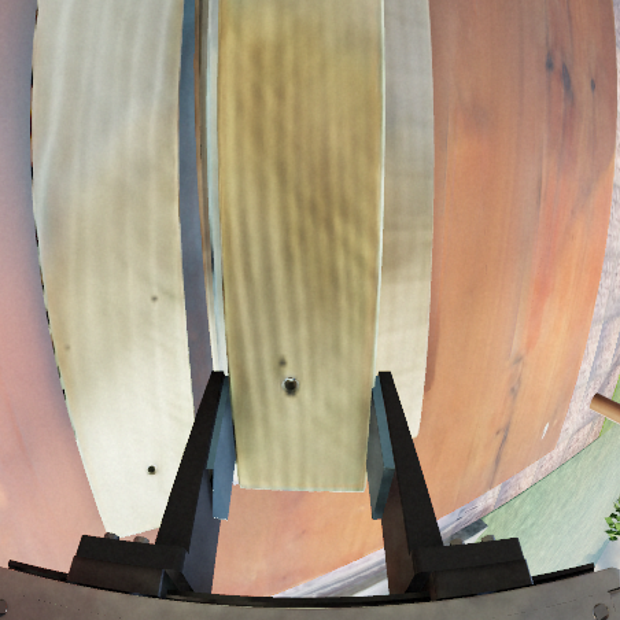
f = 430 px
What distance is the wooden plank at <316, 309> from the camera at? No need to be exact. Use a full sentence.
The camera is separated from the wooden plank at <316, 309> by 13cm.

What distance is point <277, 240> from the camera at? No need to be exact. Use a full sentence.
The camera is separated from point <277, 240> by 12cm.

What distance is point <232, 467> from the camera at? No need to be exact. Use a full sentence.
The camera is separated from point <232, 467> by 14cm.

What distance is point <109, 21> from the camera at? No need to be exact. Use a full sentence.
The camera is separated from point <109, 21> by 12cm.

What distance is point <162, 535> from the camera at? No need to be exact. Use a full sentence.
The camera is separated from point <162, 535> by 9cm.

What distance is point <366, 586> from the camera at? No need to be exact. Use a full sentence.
The camera is separated from point <366, 586> by 160cm.

